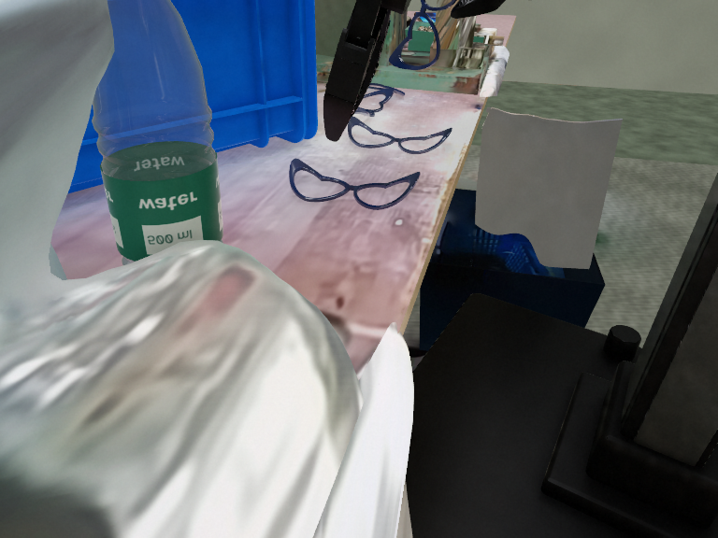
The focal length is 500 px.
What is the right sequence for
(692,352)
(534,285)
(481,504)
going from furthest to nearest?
(534,285) > (481,504) > (692,352)

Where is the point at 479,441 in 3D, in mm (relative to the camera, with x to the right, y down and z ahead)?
(183, 263, 765)

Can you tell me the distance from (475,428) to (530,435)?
0.084m

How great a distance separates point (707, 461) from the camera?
2.009 feet

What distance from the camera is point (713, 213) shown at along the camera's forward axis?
0.493 meters

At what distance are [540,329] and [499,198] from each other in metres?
0.272

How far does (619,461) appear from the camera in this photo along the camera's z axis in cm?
64.3

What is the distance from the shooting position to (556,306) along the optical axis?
1199 mm

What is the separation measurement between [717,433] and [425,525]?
1.193 ft

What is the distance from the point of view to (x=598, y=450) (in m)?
0.655

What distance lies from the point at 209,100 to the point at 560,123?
574 mm

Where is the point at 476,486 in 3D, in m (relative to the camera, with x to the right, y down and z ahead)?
(0.164, 0.304, 0.701)

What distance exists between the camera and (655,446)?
0.622 meters

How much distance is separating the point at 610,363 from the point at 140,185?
89.3 cm

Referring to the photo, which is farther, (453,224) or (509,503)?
(453,224)

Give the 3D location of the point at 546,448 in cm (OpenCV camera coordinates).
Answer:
(28.3, 27.1, 75.5)

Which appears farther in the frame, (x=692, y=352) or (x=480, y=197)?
(x=480, y=197)

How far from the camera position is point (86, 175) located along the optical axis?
474 mm

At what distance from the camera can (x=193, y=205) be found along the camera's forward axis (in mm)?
279

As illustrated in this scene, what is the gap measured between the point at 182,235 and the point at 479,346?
757mm

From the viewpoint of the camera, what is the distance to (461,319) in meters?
1.013

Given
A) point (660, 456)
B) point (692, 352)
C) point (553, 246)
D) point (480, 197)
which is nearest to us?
point (692, 352)

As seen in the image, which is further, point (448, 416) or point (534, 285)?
point (534, 285)
